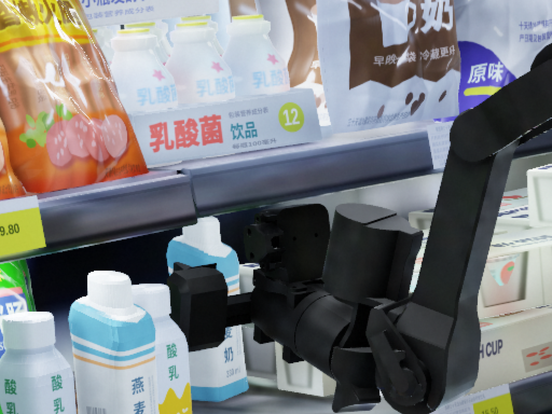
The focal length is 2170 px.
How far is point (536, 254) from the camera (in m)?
1.878
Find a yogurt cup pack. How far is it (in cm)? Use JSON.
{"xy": [520, 257], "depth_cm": 186.7}
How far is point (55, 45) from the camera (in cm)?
151.5
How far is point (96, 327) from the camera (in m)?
1.547
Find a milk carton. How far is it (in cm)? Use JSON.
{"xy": [130, 400], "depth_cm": 155.2}
